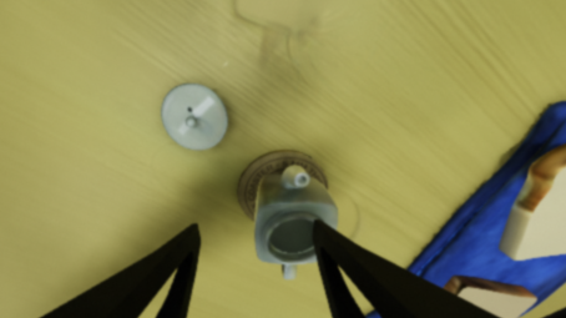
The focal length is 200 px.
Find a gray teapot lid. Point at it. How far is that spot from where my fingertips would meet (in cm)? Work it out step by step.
Where the fingertips would meet: pixel (256, 231), depth ≈ 11.6 cm
Gray teapot lid: pixel (206, 121), depth ≈ 16.5 cm
Forward = object depth - fingertip depth = 16.5 - 11.6 = 4.9 cm
Right of the fingertips ≈ -4.1 cm
Down from the fingertips ≈ -7.4 cm
Total distance = √(forward² + right² + down²) = √(4.9² + (-4.1)² + (-7.4)²) = 9.8 cm
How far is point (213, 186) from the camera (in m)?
0.21
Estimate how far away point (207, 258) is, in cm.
25.8
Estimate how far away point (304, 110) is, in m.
0.18
